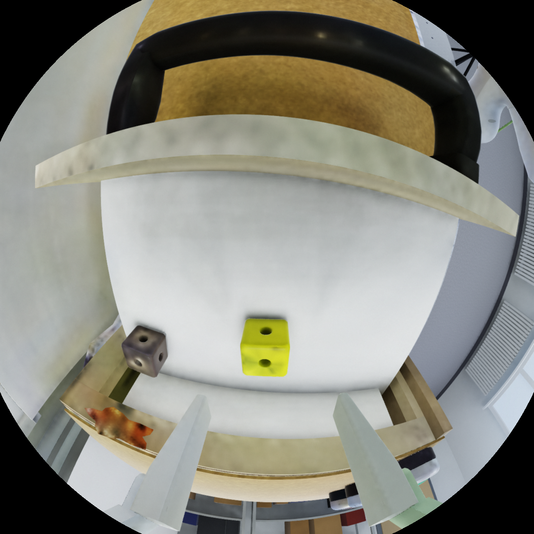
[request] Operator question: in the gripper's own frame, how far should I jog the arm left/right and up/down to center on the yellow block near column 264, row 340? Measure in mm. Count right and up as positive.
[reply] [-4, 14]
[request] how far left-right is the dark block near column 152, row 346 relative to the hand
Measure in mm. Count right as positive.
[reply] -105
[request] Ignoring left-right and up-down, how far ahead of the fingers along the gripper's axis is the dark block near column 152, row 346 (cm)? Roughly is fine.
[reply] 7
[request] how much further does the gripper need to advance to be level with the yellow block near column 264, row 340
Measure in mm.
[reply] 52
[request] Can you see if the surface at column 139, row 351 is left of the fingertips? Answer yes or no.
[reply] Yes.
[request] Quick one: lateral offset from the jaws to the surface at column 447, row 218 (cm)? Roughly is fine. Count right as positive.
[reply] 15
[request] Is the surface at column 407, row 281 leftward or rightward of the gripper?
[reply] right
